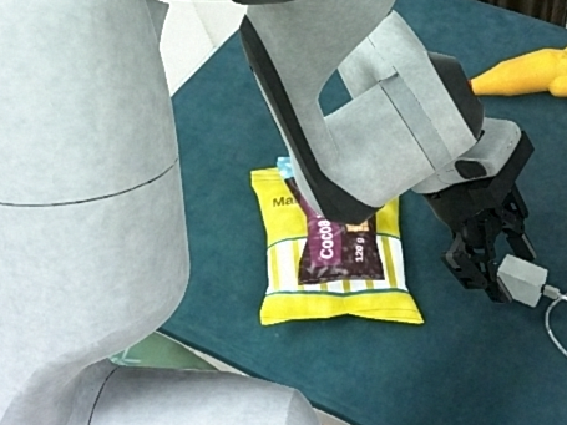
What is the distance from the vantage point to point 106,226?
1.370 feet

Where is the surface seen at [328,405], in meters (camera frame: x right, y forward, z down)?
(0.048, 0.930, 0.207)

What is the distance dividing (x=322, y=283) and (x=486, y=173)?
0.22 m

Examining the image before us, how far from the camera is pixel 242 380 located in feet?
1.71

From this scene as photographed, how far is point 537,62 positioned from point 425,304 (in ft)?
1.30

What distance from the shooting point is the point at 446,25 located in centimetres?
131.7

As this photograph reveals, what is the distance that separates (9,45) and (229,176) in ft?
2.56

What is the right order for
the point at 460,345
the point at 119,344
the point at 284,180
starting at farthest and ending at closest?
the point at 284,180, the point at 460,345, the point at 119,344

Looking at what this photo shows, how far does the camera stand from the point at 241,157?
3.873 feet

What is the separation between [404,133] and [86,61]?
1.338 feet

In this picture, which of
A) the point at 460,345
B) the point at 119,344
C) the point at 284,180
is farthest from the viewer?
the point at 284,180

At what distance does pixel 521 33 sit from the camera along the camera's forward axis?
1.29m

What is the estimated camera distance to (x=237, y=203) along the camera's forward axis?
1.13m

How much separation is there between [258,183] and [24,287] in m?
0.67

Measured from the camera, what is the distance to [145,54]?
415 millimetres

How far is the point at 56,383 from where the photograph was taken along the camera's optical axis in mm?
460

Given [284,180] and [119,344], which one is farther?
[284,180]

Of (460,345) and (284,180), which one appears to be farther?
(284,180)

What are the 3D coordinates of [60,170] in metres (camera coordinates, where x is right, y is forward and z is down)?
(-0.097, 0.400, -0.018)

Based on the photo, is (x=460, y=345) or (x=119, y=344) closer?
(x=119, y=344)

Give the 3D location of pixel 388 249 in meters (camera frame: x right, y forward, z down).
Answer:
(0.120, 0.996, 0.043)

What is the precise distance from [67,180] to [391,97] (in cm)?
41.5

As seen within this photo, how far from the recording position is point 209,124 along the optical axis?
1228 mm
